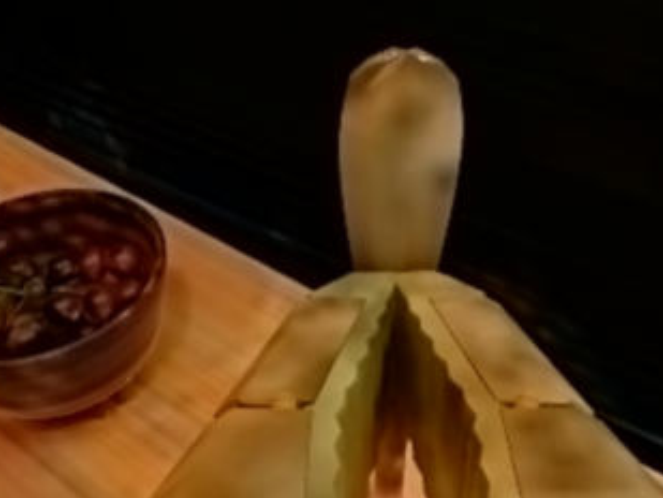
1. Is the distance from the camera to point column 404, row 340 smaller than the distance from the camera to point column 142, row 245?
Yes.
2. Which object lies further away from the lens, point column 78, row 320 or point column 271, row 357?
Point column 78, row 320.
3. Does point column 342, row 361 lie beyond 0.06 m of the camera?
Yes.
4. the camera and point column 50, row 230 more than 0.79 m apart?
No.
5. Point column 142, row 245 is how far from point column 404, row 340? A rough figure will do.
Approximately 0.37 m.
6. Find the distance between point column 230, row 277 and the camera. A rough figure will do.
Approximately 0.54 m.
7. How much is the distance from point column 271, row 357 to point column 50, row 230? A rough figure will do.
Approximately 0.42 m.
